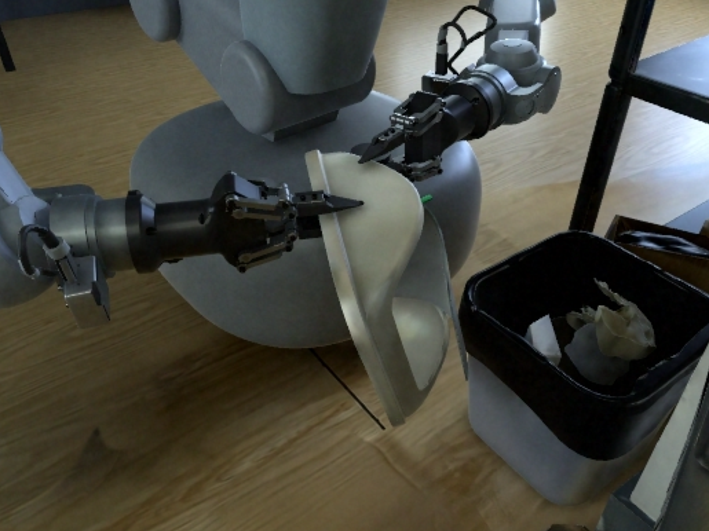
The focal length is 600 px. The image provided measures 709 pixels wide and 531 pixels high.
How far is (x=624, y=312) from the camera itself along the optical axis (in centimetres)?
69.9

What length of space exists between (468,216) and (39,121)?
134.1 centimetres

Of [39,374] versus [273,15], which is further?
[39,374]

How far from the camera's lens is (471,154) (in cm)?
100.2

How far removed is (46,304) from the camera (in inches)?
42.49

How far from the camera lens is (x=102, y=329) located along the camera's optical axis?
3.369ft

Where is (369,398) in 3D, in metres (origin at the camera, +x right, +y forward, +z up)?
(0.023, 0.903, -0.199)

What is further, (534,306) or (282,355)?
(282,355)

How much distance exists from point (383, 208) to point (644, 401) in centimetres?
33.1

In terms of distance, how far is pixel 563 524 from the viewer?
28.05 inches

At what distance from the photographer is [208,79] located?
3.496 feet

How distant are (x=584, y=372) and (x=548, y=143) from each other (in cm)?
97.3

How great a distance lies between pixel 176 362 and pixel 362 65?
544mm

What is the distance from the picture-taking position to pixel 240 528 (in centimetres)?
74.2

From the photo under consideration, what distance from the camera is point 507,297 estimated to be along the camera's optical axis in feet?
2.641

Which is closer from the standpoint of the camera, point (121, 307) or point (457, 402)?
point (457, 402)

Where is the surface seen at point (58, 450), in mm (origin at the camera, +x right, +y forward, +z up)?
(-408, 836, -255)
